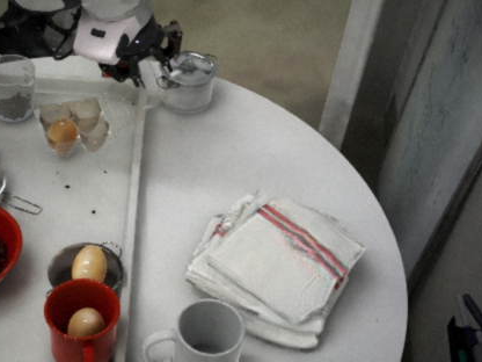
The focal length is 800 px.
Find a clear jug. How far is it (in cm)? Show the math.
Position in the image: (7, 98)
Opposite edges: (3, 120), (6, 54)
Span in the image = sqrt((6 - 3)**2 + (120 - 54)**2) = 66 px
True span ~ 10.8 cm
Depth = focal length * true span / span in the image = 800 * 10.8 / 66 = 130.9 cm
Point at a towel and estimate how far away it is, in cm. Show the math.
Position in the image: (265, 239)
Opposite edges: (238, 218), (338, 289)
Span in the image = sqrt((338 - 238)**2 + (289 - 218)**2) = 123 px
True span ~ 16.4 cm
Depth = focal length * true span / span in the image = 800 * 16.4 / 123 = 106.7 cm
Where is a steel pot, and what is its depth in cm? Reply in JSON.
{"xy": [198, 98], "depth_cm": 135.3}
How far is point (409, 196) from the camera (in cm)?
192.8
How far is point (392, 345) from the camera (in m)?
1.058
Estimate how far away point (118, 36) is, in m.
1.048
